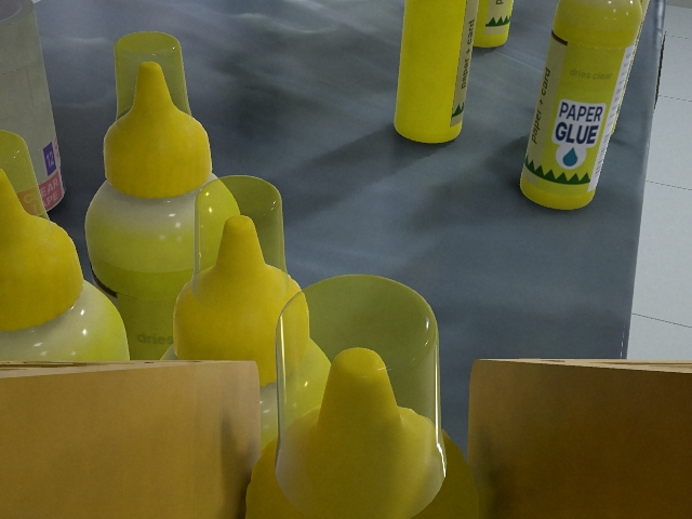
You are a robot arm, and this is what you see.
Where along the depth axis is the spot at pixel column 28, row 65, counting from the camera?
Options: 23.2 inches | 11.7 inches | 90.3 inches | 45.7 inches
11.7 inches
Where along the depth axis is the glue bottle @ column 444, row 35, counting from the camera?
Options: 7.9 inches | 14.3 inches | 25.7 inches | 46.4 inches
14.3 inches
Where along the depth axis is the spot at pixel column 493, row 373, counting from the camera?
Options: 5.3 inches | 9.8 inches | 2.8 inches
2.8 inches
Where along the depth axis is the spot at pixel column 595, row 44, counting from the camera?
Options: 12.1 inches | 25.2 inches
12.1 inches
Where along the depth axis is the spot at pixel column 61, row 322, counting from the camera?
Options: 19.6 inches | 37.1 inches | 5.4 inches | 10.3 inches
5.4 inches
